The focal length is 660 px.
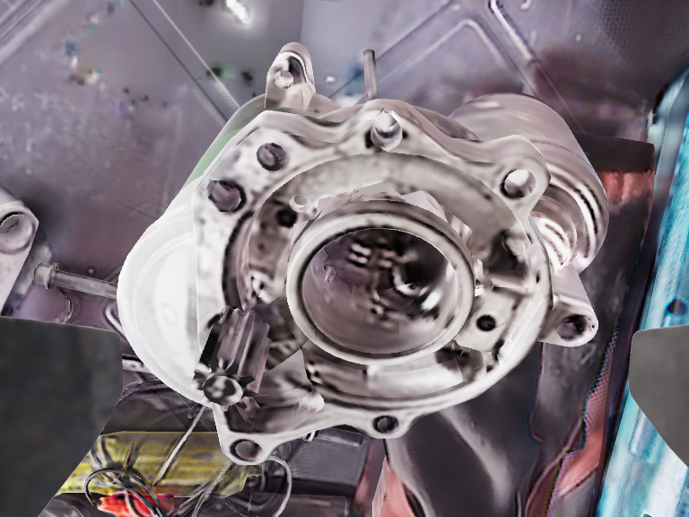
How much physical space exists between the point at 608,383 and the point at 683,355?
0.625ft

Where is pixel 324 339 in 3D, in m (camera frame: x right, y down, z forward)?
(-0.005, 0.020, 0.158)

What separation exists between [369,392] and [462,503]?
12.3 cm

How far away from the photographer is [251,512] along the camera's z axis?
0.963 ft

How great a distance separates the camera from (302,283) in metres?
0.15

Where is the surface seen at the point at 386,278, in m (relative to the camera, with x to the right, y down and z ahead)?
(0.011, 0.005, 0.179)

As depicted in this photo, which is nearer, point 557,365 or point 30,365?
point 30,365

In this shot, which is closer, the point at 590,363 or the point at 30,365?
the point at 30,365

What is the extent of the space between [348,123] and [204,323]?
0.06 metres

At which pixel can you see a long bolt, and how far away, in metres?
(47, 279), 0.267 metres

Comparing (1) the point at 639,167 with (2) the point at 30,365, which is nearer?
(2) the point at 30,365

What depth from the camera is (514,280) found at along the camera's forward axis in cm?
15.1

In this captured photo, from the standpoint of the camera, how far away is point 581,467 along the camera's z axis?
0.27 metres

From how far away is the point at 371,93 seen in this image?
0.22 metres

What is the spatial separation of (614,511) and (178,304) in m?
0.19

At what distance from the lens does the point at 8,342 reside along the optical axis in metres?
0.07

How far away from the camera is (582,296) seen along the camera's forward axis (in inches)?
6.59

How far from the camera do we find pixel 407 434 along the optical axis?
0.27 metres
